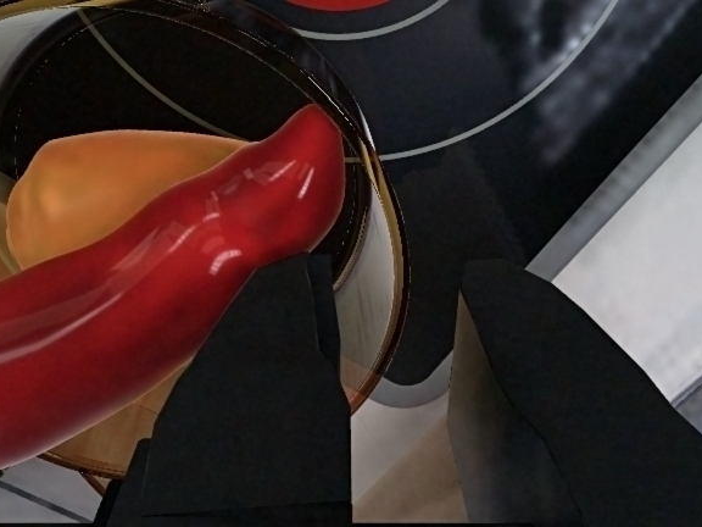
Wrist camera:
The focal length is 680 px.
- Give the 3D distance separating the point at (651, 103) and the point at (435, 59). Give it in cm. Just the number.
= 4.2
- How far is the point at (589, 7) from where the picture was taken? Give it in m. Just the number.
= 0.121
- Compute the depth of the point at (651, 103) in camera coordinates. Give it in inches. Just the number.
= 5.1
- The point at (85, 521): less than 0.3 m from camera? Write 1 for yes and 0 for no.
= 1
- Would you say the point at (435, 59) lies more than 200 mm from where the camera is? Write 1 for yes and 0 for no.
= 0
